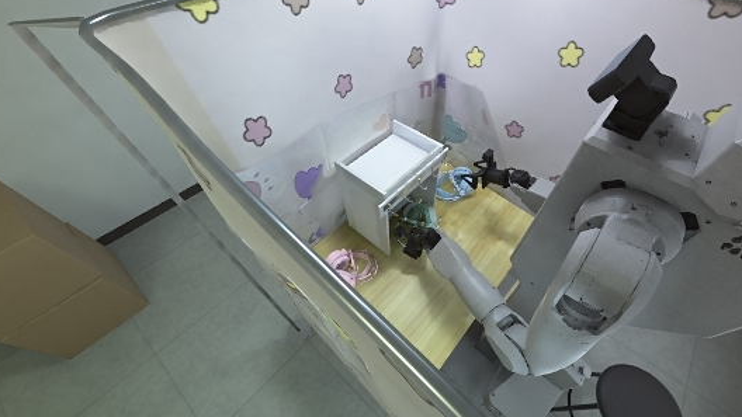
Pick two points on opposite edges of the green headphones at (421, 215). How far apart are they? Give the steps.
True size: about 15.2 cm
Edges: (403, 211), (436, 218)
Size in pixels = sqrt((436 - 403)^2 + (218 - 211)^2) = 34 px
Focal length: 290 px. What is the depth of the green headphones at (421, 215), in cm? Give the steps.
Depth = focal length * true size / size in pixels = 290 * 15.2 / 34 = 129.6 cm
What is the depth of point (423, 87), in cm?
124.8
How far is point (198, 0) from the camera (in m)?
0.575
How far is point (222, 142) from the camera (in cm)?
71.0
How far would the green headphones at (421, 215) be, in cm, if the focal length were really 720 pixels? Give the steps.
Depth = focal length * true size / size in pixels = 720 * 15.2 / 34 = 321.9 cm
